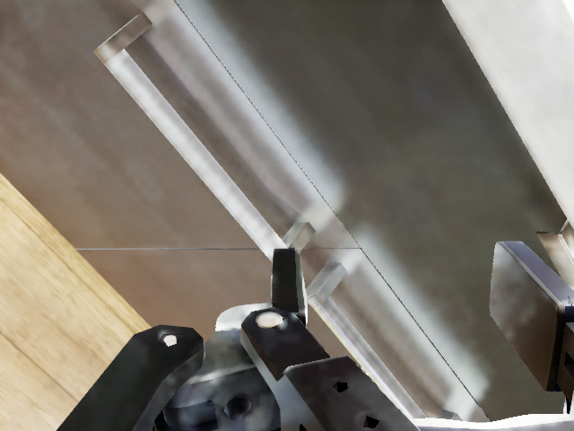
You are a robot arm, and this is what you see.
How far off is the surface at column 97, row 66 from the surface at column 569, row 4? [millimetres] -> Just about 334 mm.
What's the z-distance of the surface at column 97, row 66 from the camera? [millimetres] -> Depth: 435 mm.
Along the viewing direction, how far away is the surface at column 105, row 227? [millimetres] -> About 718 mm from the camera.
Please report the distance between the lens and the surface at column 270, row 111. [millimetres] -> About 343 mm from the camera.
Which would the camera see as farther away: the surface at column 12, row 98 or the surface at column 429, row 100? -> The surface at column 12, row 98 sits farther back.
